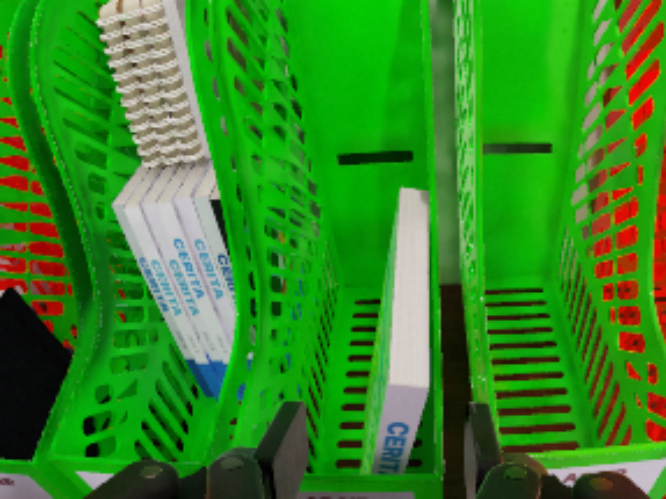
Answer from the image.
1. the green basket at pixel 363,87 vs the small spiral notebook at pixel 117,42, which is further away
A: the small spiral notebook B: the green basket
B
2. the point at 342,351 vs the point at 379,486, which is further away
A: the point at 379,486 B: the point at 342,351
B
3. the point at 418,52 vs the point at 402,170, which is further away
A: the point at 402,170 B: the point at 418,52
A
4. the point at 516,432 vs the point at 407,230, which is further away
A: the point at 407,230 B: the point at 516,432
B
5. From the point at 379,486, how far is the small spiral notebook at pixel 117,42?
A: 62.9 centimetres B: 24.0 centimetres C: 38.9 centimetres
B
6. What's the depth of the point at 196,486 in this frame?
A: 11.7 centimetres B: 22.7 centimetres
A
